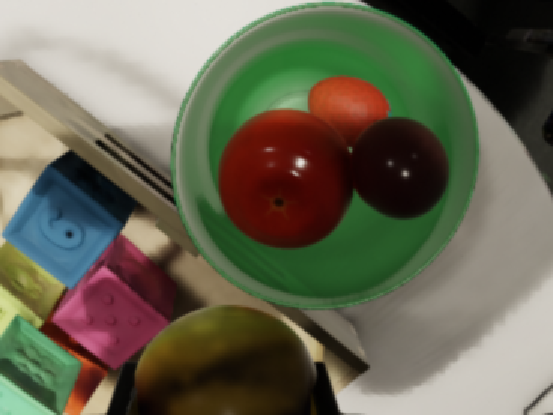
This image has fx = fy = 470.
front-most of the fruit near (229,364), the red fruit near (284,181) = The fruit.
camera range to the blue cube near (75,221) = 251 millimeters.
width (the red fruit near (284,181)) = 69 millimeters.
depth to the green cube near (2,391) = 238 millimeters.
